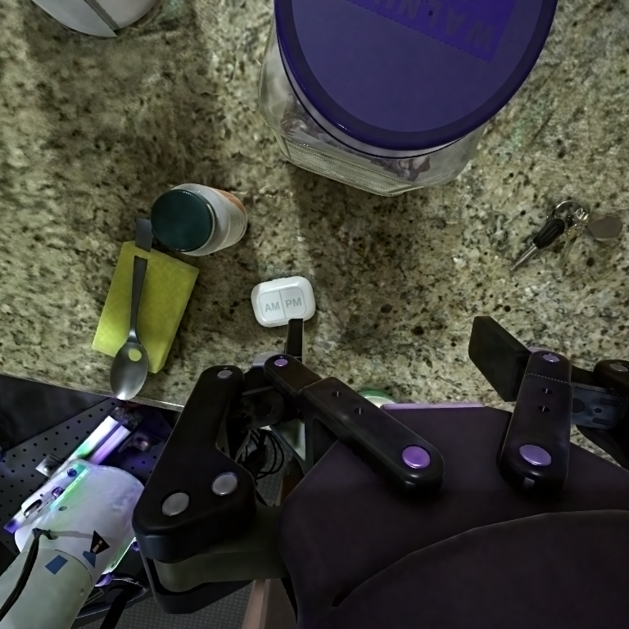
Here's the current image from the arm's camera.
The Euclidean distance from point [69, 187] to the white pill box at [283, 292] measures 21.8 cm.
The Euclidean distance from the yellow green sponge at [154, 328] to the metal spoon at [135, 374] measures 5.2 cm.
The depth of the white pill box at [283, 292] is 32.4 cm.
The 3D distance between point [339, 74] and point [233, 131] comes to 19.1 cm.
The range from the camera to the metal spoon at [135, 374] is 34.5 cm.
